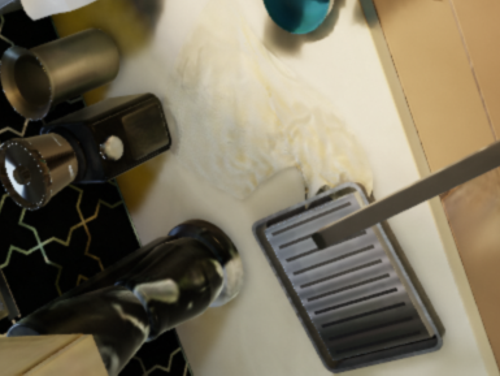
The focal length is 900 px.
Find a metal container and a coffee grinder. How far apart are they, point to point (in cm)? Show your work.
Metal container: at (56, 61), depth: about 152.9 cm
Coffee grinder: at (109, 147), depth: about 148.5 cm
Offset in the image plane: about 17.4 cm
Depth offset = 152.9 - 148.5 = 4.4 cm
Distance = sqrt(offset in the image plane^2 + depth offset^2) = sqrt(17.4^2 + 4.4^2) = 17.9 cm
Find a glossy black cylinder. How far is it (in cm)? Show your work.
Position in the image: (144, 297)
Edge pixels: (107, 268), (150, 340)
Size in pixels = sqrt((150 - 107)^2 + (340 - 268)^2) = 84 px
Physical size: about 14.9 cm
Depth = focal length * physical size / size in pixels = 900 * 14.9 / 84 = 159.6 cm
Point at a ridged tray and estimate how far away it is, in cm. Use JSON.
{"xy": [387, 312], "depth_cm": 140.7}
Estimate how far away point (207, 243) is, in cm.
160.2
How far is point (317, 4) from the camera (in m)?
1.316
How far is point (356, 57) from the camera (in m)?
1.311
